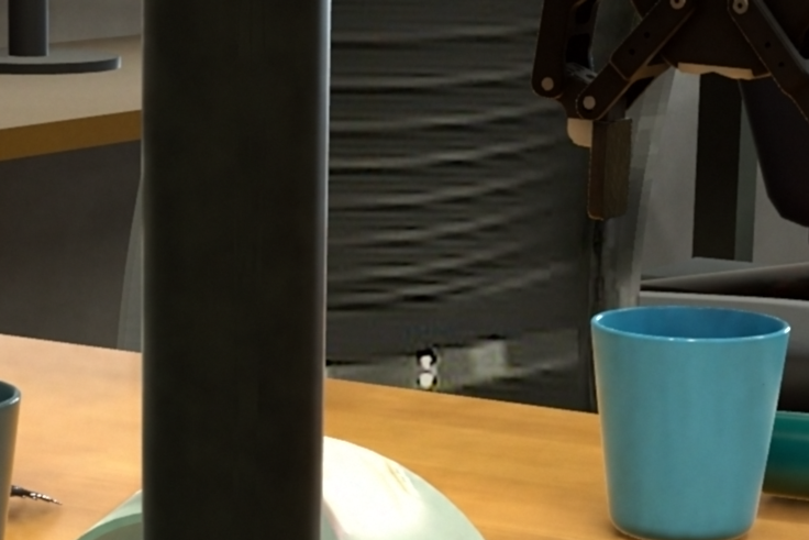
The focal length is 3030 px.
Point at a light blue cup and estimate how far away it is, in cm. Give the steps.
Position in the image: (678, 456)
Opposite edges: (600, 425), (772, 425)
Size in pixels = 772 - 600 = 172 px
Actual size ≈ 6.6 cm
Depth = focal length · actual size / size in pixels = 3030 · 6.6 / 172 = 116.3 cm
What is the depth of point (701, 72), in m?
1.14
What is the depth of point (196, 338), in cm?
55.9
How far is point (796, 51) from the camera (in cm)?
111.7
